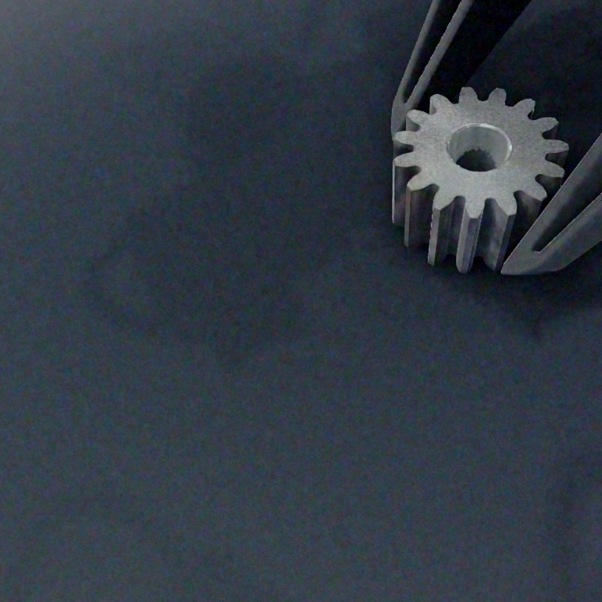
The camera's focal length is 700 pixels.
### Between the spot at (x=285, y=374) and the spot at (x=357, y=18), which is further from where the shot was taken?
the spot at (x=357, y=18)

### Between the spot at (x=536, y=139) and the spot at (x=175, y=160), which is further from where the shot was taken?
the spot at (x=175, y=160)

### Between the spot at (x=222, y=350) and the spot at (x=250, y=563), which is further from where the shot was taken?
the spot at (x=222, y=350)

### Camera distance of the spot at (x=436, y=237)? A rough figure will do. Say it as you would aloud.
seven inches

